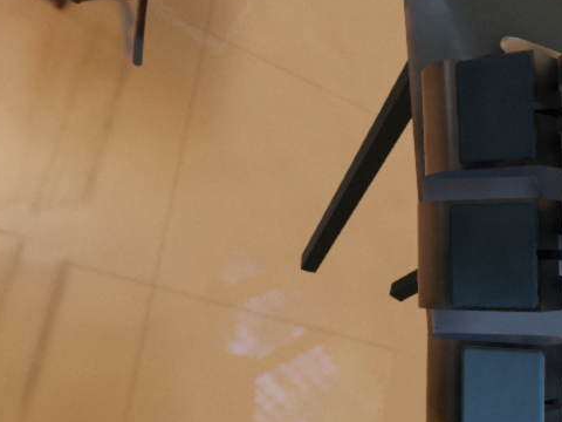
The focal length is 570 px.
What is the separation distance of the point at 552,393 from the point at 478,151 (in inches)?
2.04

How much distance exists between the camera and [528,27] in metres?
0.314

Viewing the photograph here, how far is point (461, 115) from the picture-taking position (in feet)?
0.387

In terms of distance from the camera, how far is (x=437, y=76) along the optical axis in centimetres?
12.3

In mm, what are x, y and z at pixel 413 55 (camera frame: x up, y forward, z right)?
(66, 238, 56)

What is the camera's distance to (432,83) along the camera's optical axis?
12.4 cm

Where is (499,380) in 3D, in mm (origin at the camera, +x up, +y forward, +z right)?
(-34, 111, 44)

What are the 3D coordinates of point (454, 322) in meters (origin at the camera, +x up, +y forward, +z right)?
(-0.036, 0.177, 0.056)

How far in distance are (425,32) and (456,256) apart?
16.2cm

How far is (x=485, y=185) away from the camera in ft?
0.725

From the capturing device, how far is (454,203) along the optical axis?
0.123 metres

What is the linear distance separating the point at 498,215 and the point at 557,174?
0.137 meters

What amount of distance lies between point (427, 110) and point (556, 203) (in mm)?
35

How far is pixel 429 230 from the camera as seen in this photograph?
12.6 cm

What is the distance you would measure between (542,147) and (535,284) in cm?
2.9

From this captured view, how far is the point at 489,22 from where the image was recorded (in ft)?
0.955

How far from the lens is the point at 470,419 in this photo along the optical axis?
0.112 meters
